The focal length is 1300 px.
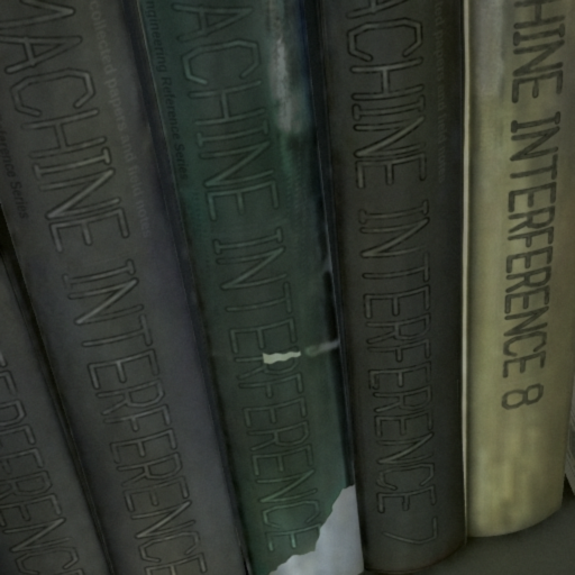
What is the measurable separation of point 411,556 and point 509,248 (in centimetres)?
12.6

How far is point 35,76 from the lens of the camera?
0.315m

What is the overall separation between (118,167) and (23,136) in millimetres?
26

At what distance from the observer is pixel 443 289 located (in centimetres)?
38.9

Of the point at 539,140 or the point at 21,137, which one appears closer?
the point at 21,137

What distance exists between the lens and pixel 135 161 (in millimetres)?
337

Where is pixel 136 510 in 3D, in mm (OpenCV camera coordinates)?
(-47, 70, 406)

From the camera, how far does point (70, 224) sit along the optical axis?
340 mm

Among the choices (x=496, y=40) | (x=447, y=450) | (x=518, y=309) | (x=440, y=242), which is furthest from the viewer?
(x=447, y=450)

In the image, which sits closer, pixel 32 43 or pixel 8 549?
pixel 32 43

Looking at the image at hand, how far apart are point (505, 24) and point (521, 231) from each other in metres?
0.069

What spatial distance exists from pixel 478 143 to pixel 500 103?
14 millimetres

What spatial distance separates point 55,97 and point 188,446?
0.126 meters

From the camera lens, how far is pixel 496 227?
383 millimetres

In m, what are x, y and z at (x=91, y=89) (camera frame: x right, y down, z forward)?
(-0.048, -0.049, 0.321)

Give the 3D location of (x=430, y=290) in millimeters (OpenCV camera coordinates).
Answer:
(43, 1, 386)

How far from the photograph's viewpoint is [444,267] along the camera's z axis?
0.384 meters

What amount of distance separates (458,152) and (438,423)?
0.100m

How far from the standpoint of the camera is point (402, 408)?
411 mm

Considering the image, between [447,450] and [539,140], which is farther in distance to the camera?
[447,450]

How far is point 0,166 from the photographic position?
1.082ft

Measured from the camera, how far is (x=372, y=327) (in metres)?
0.391

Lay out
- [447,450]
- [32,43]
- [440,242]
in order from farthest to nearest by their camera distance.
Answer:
[447,450] > [440,242] > [32,43]
